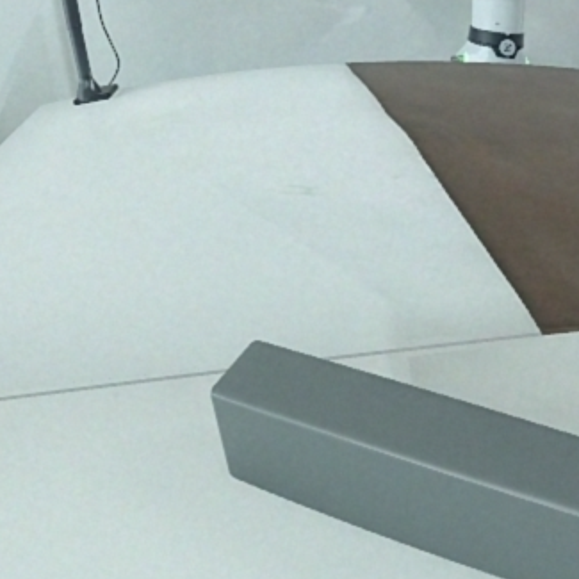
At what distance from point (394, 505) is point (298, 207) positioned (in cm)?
33.4

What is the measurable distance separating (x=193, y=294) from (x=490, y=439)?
10.02 inches

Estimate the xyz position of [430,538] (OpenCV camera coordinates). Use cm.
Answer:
(5.9, 10.3, 21.8)

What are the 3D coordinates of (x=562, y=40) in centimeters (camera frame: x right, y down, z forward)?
(82.4, -79.7, 152.8)

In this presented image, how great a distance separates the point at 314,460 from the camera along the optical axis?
0.226m

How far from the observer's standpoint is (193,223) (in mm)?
498

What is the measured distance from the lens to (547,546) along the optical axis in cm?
18.5

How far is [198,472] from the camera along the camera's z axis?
273mm

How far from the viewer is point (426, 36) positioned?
1526 millimetres

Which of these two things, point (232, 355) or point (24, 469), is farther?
point (232, 355)

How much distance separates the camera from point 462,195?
1.676ft

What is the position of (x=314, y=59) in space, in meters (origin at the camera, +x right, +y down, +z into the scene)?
(0.069, -0.660, 1.553)

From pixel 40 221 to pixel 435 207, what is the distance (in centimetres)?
38.2

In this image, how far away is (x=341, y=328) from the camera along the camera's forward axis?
0.361m

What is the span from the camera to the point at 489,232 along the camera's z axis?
45.1 centimetres

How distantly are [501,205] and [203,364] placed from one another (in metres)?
0.310

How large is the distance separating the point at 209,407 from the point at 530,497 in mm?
186

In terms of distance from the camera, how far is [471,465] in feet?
0.635

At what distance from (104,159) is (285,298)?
396mm

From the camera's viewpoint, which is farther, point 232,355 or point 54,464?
point 232,355
